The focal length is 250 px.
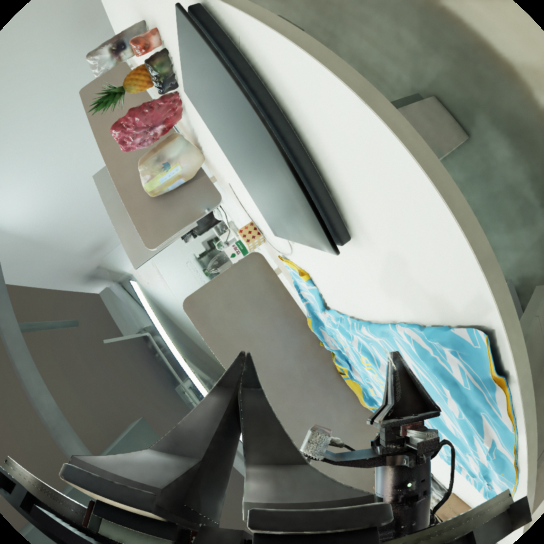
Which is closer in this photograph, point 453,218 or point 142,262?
point 453,218

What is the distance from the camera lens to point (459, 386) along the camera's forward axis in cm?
21.6

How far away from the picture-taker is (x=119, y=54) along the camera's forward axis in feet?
1.19

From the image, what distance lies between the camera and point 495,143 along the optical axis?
1.633 ft

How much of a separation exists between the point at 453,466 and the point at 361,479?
0.95 metres

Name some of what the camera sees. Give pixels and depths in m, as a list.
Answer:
- laptop [222,68]: 0.194 m
- grey packet [107,60]: 0.356 m
- pineapple [133,81]: 0.426 m
- plastic bottle [240,251]: 0.902 m
- bumpy red block [128,131]: 0.508 m
- dark snack bag [165,83]: 0.433 m

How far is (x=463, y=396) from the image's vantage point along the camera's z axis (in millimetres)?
213

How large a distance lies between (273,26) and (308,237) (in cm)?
24.6

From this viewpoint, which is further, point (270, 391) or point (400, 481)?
point (270, 391)

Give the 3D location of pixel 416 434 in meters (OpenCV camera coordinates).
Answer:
(0.109, 0.123, 0.139)

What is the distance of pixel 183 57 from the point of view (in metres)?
0.26

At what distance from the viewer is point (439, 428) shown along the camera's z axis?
311 mm

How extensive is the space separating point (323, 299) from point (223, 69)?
49.8 cm

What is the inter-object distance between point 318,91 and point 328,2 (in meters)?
1.05

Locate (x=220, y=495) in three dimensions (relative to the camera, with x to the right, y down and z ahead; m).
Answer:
(-0.018, 0.078, 0.061)

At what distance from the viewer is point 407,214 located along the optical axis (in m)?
0.17

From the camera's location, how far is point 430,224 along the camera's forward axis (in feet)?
0.52

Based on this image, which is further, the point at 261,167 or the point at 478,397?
the point at 261,167
